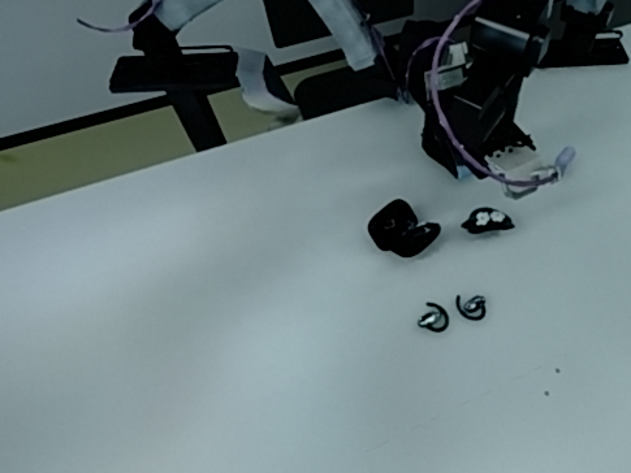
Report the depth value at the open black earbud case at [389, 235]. 72.8 centimetres
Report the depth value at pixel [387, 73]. 82.9 centimetres
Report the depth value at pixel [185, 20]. 90.8 centimetres
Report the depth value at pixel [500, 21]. 52.0 centimetres
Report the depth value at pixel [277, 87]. 111.4 centimetres
